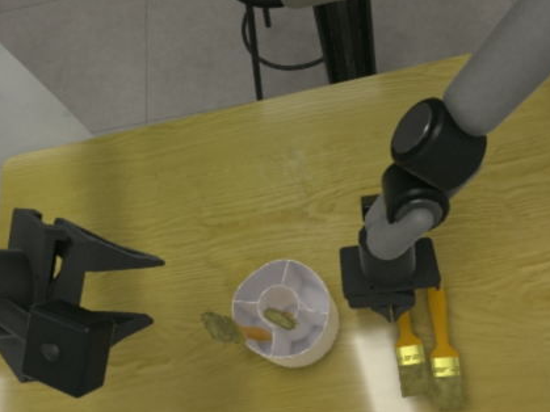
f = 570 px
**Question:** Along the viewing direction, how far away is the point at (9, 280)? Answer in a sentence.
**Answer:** Its depth is about 34.8 centimeters.

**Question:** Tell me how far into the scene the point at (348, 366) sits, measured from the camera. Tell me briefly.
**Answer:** Roughly 75.0 centimeters.

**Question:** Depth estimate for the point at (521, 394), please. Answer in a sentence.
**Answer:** It's about 69.2 centimeters away.

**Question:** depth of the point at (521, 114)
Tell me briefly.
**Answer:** Depth: 83.3 centimeters.

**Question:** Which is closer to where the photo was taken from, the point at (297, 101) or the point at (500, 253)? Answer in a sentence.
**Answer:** The point at (500, 253) is closest.

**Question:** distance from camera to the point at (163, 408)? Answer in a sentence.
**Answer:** The depth is 78.3 centimeters.

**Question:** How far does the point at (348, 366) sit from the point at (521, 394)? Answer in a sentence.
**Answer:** It comes to 21.9 centimeters.

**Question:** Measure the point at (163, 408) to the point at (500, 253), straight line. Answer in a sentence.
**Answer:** It comes to 51.2 centimeters.

